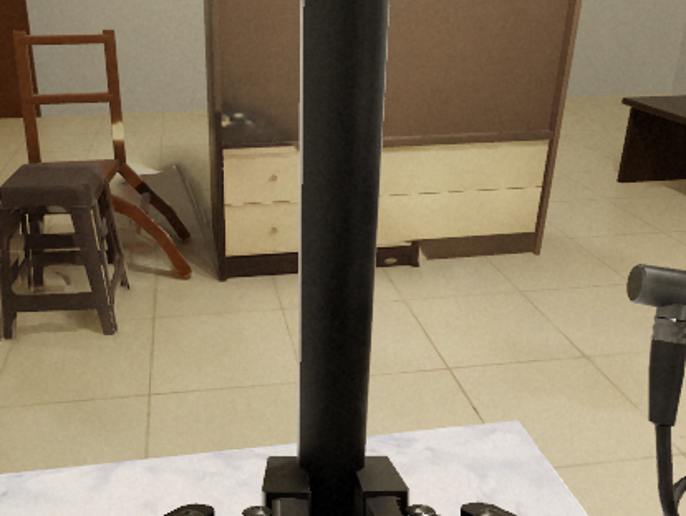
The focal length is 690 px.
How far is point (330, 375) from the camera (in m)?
0.111
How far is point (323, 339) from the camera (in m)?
0.108
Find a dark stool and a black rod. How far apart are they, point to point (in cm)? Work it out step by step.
Dark stool: at (68, 194), depth ≈ 193.0 cm
Black rod: at (335, 88), depth ≈ 9.3 cm
Gap across the image ≈ 61.2 cm
Depth gap = 193.0 − 9.3 = 183.7 cm
Straight-line distance = √(gap across the image² + depth gap²) = √(61.2² + 183.7²) = 193.6 cm
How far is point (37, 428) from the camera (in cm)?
165.7
